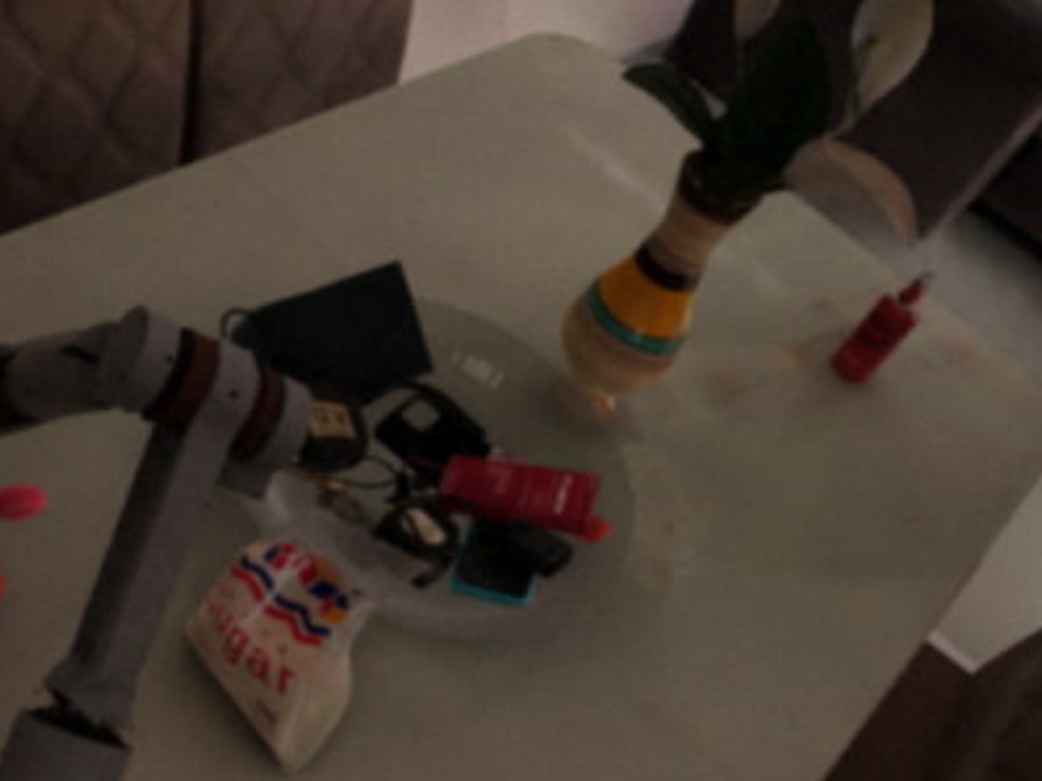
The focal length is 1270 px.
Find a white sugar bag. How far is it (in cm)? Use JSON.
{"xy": [317, 589], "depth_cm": 94.9}
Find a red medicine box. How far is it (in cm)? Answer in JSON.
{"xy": [484, 487], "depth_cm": 114.7}
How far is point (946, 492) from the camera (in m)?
1.437
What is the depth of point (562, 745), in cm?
107.2
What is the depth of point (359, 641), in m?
1.079
